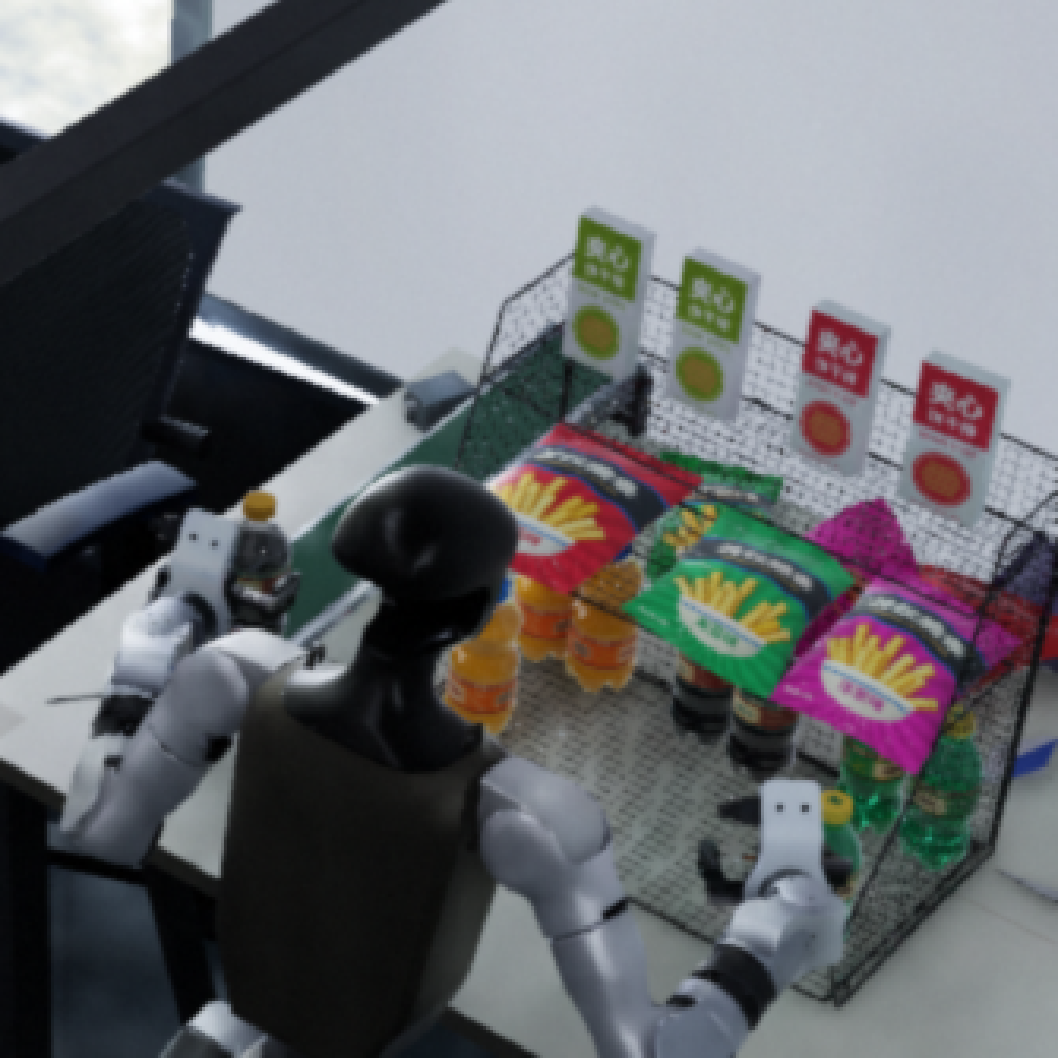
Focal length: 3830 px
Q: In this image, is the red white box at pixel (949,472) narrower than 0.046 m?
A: no
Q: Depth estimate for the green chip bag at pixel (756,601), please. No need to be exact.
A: 3.2 m
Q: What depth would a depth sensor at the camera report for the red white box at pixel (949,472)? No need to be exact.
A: 3.1 m
